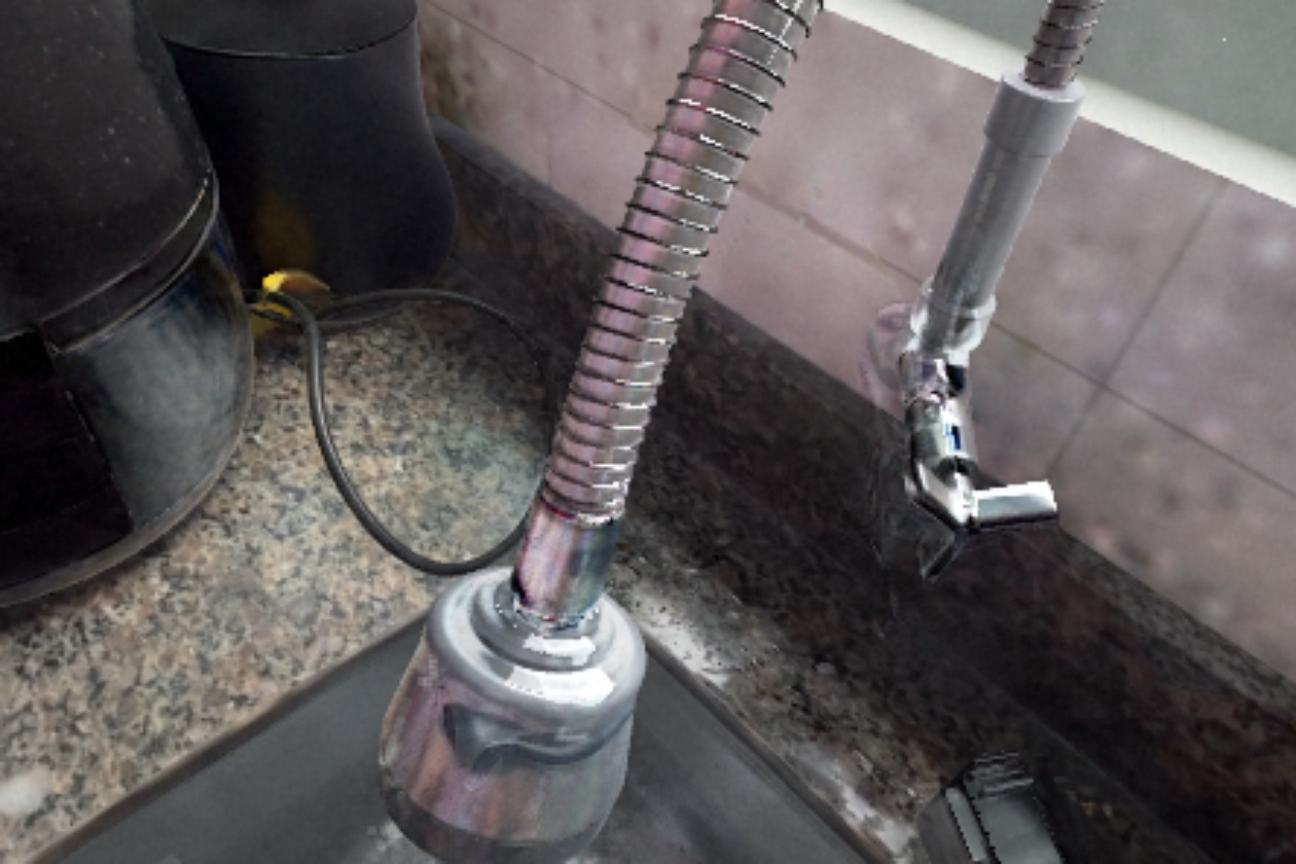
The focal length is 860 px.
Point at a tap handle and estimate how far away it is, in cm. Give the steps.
Position in the image: (1017, 512)
Opposite edges: (932, 516), (1053, 494)
Span in the image = sqrt((1053 - 932)**2 + (516 - 494)**2) = 123 px
True span ~ 4.2 cm
Distance = focal length * true span / span in the image = 860 * 4.2 / 123 = 29.4 cm
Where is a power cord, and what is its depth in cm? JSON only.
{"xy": [284, 287], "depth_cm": 49.4}
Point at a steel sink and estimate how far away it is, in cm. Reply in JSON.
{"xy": [229, 739], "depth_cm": 37.7}
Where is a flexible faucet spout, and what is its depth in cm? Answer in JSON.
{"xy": [456, 725], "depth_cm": 15.6}
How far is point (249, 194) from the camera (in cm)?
48.4
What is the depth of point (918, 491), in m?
0.270
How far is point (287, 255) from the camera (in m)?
0.501
